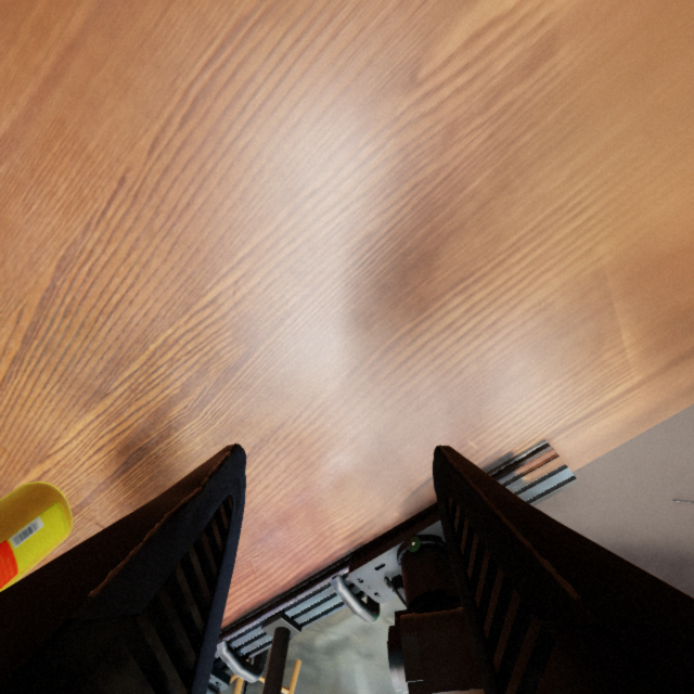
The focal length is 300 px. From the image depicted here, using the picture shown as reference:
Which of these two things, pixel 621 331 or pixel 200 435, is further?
pixel 200 435

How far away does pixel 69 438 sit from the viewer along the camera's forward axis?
372 mm

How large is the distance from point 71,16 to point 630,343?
22.90 inches

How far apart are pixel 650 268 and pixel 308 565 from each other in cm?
53.8

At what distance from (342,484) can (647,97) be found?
1.554ft

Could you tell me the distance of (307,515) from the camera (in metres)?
0.397

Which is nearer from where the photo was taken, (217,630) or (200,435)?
(217,630)

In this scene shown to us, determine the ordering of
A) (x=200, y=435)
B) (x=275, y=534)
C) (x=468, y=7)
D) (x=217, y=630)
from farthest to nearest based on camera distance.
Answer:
1. (x=275, y=534)
2. (x=200, y=435)
3. (x=468, y=7)
4. (x=217, y=630)

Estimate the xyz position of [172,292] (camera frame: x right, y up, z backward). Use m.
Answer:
(-0.180, 0.057, -0.308)

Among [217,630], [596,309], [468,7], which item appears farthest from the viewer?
[596,309]

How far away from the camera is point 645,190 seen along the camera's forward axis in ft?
0.862

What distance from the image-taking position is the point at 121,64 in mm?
248

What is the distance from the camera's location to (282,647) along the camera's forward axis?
0.407 m

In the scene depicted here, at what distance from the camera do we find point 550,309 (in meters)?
0.299

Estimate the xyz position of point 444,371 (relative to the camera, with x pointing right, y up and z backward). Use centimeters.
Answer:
(10.6, -2.7, -32.4)

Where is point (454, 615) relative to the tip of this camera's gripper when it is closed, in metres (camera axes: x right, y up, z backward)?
(0.097, -0.198, -0.163)

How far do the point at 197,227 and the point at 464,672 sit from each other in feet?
1.419

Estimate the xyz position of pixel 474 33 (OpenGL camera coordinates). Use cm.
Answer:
(10.0, 24.6, -23.3)

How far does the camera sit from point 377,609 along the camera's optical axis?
41.6cm

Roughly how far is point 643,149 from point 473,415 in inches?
11.16

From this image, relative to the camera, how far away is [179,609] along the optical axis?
0.205ft

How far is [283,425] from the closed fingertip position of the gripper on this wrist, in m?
0.273

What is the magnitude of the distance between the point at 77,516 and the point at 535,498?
60.5 cm

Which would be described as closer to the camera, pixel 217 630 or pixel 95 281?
pixel 217 630

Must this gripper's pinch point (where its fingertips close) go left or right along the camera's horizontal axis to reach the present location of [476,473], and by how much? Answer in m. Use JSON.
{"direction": "right", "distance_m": 0.034}

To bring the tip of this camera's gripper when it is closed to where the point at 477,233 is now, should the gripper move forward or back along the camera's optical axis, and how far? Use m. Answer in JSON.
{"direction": "forward", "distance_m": 0.182}

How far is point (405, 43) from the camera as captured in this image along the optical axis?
23.7 cm
